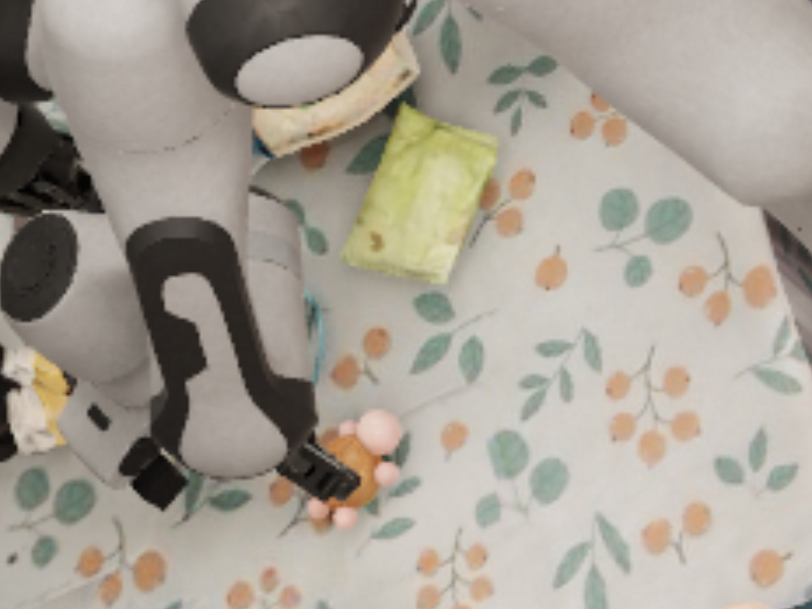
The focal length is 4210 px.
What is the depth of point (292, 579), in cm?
283.4
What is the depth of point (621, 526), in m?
2.720
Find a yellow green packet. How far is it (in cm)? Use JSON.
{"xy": [404, 225], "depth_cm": 288.7}
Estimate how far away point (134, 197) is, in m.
2.337
